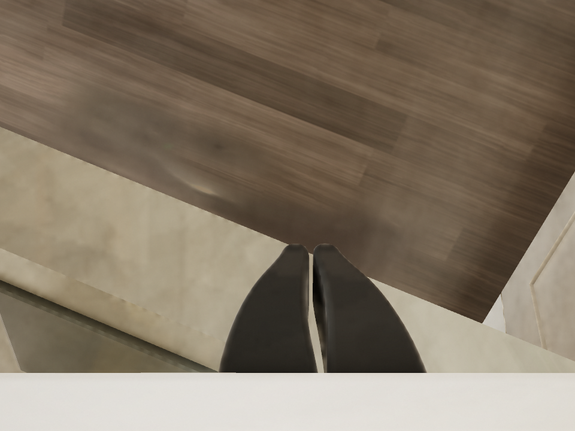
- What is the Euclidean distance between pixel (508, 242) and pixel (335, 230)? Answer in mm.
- 208 millimeters
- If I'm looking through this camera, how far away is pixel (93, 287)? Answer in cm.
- 25.8 centimeters
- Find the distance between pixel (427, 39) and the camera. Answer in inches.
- 26.9 inches
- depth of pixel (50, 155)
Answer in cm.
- 29.2 centimeters
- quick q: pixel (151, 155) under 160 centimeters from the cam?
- Yes
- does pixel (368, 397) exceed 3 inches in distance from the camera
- Yes
